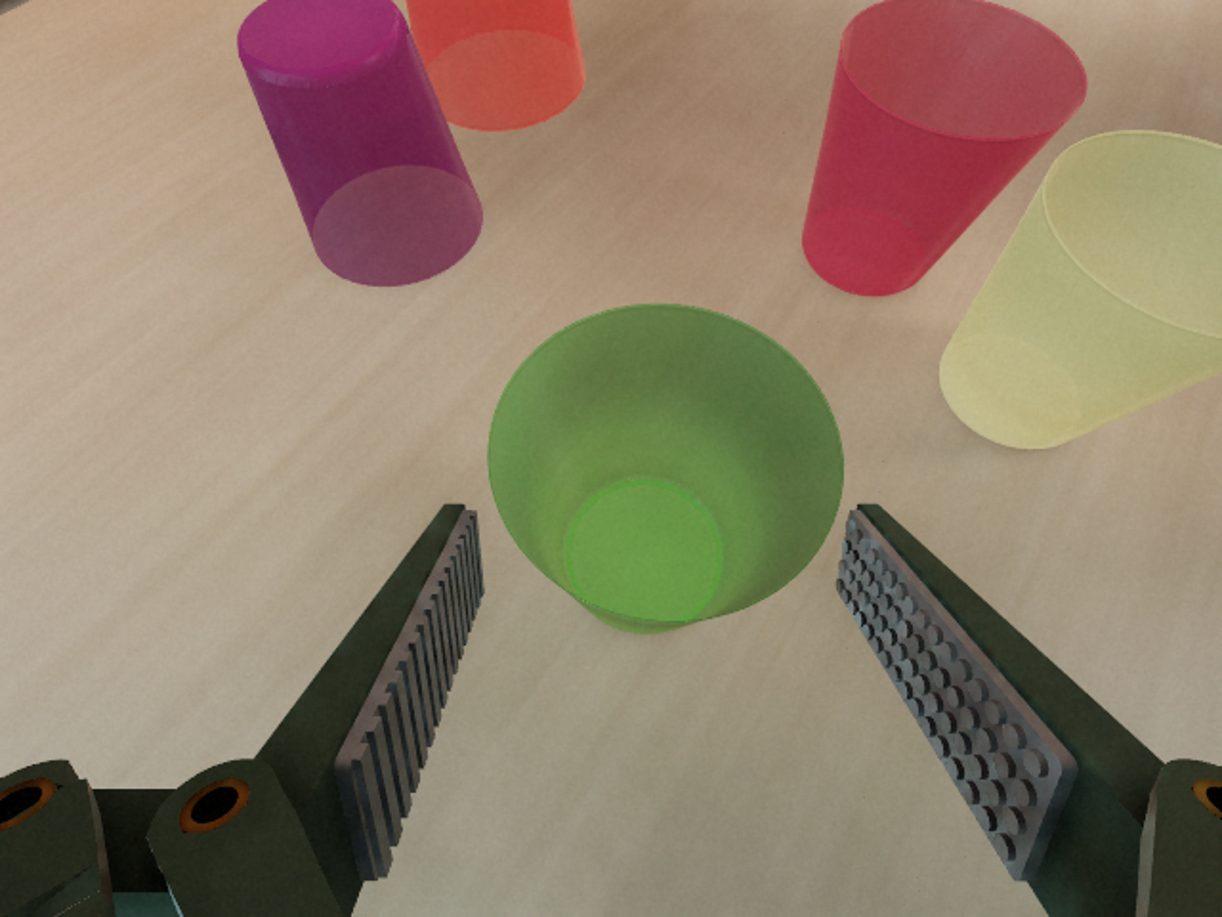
How far from the camera would you say the purple plastic cup at (356, 62) is in mm? Digits only. -> 187
How far from the camera would you say the red plastic cup at (896, 201) is in mm? Digits only. -> 202
How far from the camera would you say the yellow plastic cup at (1133, 314) is in mm? Digits only. -> 148
How far from the camera would you say the green plastic cup at (711, 459) is in mm? Digits only. -> 189
